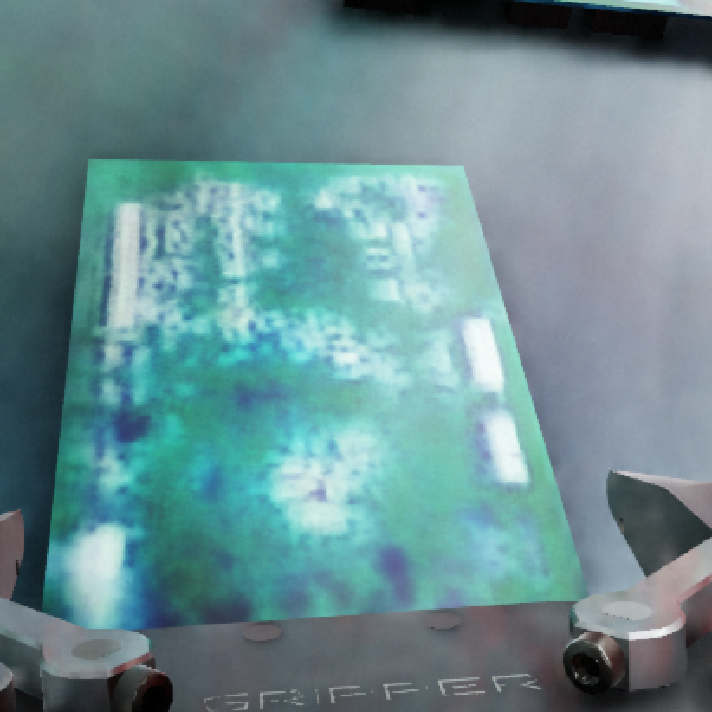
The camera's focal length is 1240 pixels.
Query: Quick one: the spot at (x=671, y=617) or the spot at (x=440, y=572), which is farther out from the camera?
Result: spot at (x=440, y=572)
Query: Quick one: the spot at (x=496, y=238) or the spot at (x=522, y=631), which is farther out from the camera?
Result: spot at (x=496, y=238)
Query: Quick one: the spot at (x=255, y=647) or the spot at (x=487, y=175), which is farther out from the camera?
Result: spot at (x=487, y=175)
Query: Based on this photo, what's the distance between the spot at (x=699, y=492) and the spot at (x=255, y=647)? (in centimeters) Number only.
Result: 8.2
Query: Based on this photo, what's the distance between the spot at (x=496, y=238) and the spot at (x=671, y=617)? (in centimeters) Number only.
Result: 21.7
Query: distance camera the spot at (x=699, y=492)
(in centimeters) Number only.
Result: 18.8
